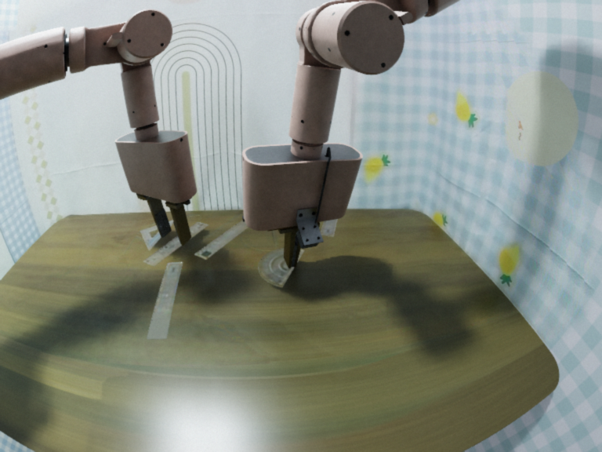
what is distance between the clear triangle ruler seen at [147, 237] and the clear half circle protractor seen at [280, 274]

about 28.4 centimeters

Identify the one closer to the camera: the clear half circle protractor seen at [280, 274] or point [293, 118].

point [293, 118]

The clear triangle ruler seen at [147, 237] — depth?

about 46.6 centimeters

